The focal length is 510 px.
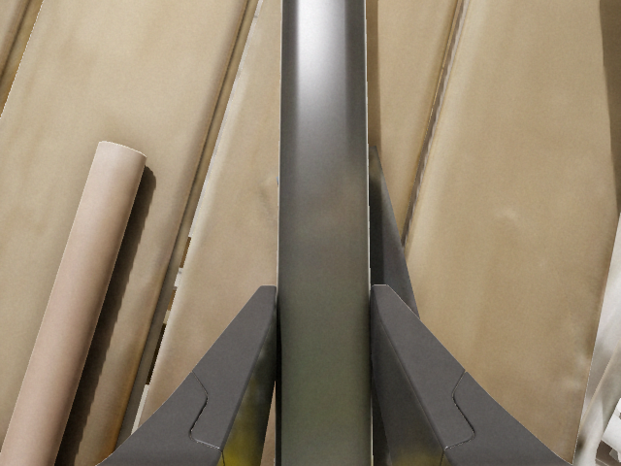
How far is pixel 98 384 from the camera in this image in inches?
8.63

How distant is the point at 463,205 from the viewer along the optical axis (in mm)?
235

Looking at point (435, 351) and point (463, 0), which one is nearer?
point (435, 351)

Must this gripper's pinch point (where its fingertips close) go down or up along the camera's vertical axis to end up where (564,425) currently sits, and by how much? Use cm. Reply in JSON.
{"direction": "down", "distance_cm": 6.9}

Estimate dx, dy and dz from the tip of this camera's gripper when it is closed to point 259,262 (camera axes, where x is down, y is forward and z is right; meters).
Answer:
(-0.004, 0.102, -0.024)

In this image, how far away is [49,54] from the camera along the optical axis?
0.236m

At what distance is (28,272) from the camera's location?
0.224 m

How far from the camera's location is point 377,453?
0.712ft

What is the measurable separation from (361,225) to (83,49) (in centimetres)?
18.7

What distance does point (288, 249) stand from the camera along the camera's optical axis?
117 mm

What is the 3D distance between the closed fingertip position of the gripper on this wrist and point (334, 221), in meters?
0.021

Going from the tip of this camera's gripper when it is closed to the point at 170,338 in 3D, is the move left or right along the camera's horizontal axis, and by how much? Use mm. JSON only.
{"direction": "left", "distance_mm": 62}

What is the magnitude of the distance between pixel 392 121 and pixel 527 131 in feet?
0.213

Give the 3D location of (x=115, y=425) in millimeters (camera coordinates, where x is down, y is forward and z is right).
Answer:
(82, 217, -83)

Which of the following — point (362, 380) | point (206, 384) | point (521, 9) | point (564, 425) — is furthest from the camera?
point (521, 9)

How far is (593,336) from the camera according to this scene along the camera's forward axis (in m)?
0.230

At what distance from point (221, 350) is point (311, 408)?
0.092 ft

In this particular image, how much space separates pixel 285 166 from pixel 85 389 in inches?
6.21

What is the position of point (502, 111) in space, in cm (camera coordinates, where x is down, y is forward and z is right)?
(-5.8, 24.1, 9.1)

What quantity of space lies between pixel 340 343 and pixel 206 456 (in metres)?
0.047

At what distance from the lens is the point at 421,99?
23.7 centimetres

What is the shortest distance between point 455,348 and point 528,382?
36 millimetres

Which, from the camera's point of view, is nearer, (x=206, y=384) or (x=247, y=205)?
(x=206, y=384)

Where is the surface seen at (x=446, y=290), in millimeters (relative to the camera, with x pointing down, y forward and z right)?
(26, 230, 62)

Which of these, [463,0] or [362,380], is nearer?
[362,380]

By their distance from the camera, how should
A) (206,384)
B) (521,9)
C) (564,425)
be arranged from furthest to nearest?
1. (521,9)
2. (564,425)
3. (206,384)

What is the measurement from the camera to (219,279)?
224mm
